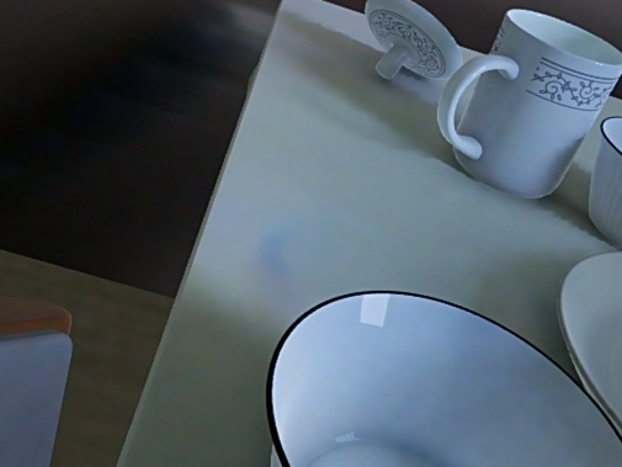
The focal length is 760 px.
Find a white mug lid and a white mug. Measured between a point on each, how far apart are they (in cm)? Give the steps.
White mug lid: pixel (434, 47), depth ≈ 57.6 cm
White mug: pixel (515, 110), depth ≈ 46.6 cm
Gap in the image plane ≈ 6.3 cm
Depth gap = 57.6 − 46.6 = 11.0 cm
Total distance = √(gap in the image plane² + depth gap²) = √(6.3² + 11.0²) = 12.7 cm
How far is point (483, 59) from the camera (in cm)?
44.9
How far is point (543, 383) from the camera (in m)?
0.250
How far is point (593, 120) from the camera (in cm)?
47.7
